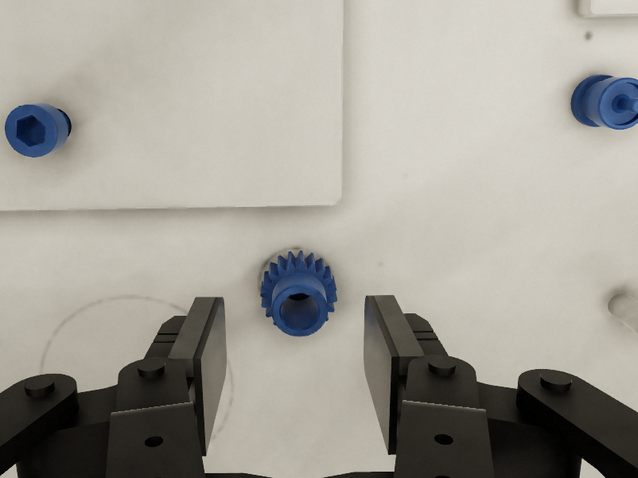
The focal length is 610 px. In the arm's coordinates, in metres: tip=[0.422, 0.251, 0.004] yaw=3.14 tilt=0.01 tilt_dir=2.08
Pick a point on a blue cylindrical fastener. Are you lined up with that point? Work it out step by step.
Blue cylindrical fastener: at (47, 123)
Spot straight below the gripper: (293, 289)
Error right in the picture ~ -0.058 m
Error up in the picture ~ 0.054 m
Picture right, in the arm's axes = (cos(yaw), sin(yaw)) = (cos(3.14), sin(3.14)) = (-1.000, 0.002)
Picture up, in the arm's axes = (-sin(yaw), cos(yaw)) = (-0.002, -1.000)
Move = error right * picture right + error up * picture up = -0.058 * (-1.000, 0.002) + 0.054 * (-0.002, -1.000) = (0.058, -0.054) m
Target = tip + move = (0.422, 0.251) + (0.058, -0.054) = (0.480, 0.197) m
Length of the move = sqrt(0.058**2 + (-0.054)**2) = 0.079 m
Lined up (within 0.02 m)? 0.079 >= 0.02, so no
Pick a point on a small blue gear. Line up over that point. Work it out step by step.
Small blue gear: at (319, 281)
Spot straight below the gripper: (293, 289)
Error right in the picture ~ 0.007 m
Error up in the picture ~ 0.006 m
Picture right, in the arm's axes = (cos(yaw), sin(yaw)) = (cos(3.14), sin(3.14)) = (-1.000, 0.002)
Picture up, in the arm's axes = (-sin(yaw), cos(yaw)) = (-0.002, -1.000)
Move = error right * picture right + error up * picture up = 0.007 * (-1.000, 0.002) + 0.006 * (-0.002, -1.000) = (-0.007, -0.006) m
Target = tip + move = (0.422, 0.251) + (-0.007, -0.006) = (0.415, 0.245) m
Length of the move = sqrt((-0.007)**2 + (-0.006)**2) = 0.009 m
Lined up already (within 0.02 m)? 0.009 < 0.02, so yes
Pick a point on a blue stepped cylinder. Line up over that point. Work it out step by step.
Blue stepped cylinder: at (589, 98)
Spot straight below the gripper: (293, 289)
Error right in the picture ~ 0.079 m
Error up in the picture ~ 0.056 m
Picture right, in the arm's axes = (cos(yaw), sin(yaw)) = (cos(3.14), sin(3.14)) = (-1.000, 0.002)
Picture up, in the arm's axes = (-sin(yaw), cos(yaw)) = (-0.002, -1.000)
Move = error right * picture right + error up * picture up = 0.079 * (-1.000, 0.002) + 0.056 * (-0.002, -1.000) = (-0.079, -0.056) m
Target = tip + move = (0.422, 0.251) + (-0.079, -0.056) = (0.343, 0.195) m
Length of the move = sqrt((-0.079)**2 + (-0.056)**2) = 0.097 m
Lined up already (within 0.02 m)? 0.097 >= 0.02, so no
